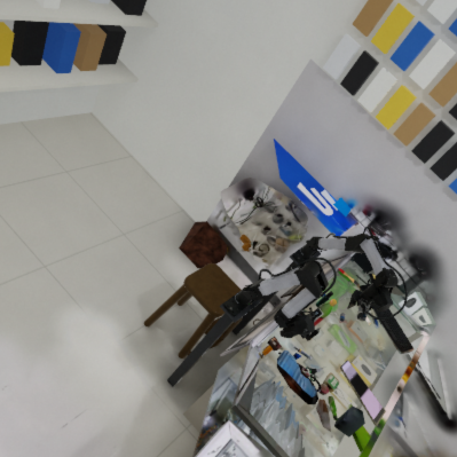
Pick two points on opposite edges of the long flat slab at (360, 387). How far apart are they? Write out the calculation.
Actual span ≈ 28.5 cm
Edge pixels: (345, 362), (380, 419)
Span in pixels = √((380 − 345)² + (419 − 362)²) = 67 px
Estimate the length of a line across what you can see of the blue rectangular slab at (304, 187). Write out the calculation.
Actual span ≈ 58.4 cm
Edge pixels: (277, 160), (348, 231)
Span in pixels = √((348 − 277)² + (231 − 160)²) = 100 px
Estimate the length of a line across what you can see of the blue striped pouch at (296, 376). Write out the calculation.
Actual span ≈ 24.1 cm
Edge pixels: (278, 358), (318, 398)
Span in pixels = √((318 − 278)² + (398 − 358)²) = 57 px
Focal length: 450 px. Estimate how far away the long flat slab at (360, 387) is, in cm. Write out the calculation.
Distance from the camera = focal length × actual span / span in pixels = 450 × 28.5 / 67 = 191.4 cm
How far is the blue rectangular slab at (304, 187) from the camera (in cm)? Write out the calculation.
Distance from the camera = focal length × actual span / span in pixels = 450 × 58.4 / 100 = 262.8 cm
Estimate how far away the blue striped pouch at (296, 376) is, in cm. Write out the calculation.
Distance from the camera = focal length × actual span / span in pixels = 450 × 24.1 / 57 = 190.3 cm
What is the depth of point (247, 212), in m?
3.005
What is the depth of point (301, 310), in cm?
180.3
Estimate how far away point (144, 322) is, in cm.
260.8
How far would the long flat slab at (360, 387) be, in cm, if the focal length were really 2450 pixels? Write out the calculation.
Distance from the camera = focal length × actual span / span in pixels = 2450 × 28.5 / 67 = 1042.2 cm
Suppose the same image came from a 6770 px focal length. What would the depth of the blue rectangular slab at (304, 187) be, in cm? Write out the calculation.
Distance from the camera = focal length × actual span / span in pixels = 6770 × 58.4 / 100 = 3953.7 cm
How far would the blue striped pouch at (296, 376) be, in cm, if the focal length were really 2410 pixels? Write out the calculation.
Distance from the camera = focal length × actual span / span in pixels = 2410 × 24.1 / 57 = 1019.0 cm
